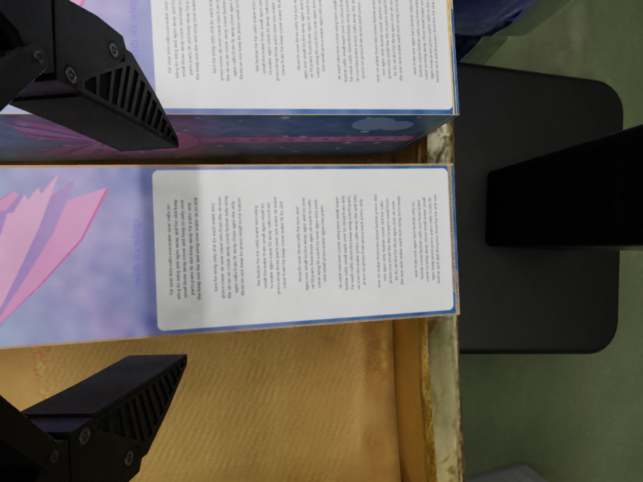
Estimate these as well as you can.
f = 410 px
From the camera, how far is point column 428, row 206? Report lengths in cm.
~22.9 cm
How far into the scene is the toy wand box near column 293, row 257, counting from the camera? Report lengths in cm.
~21.6 cm
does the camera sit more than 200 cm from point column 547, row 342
no
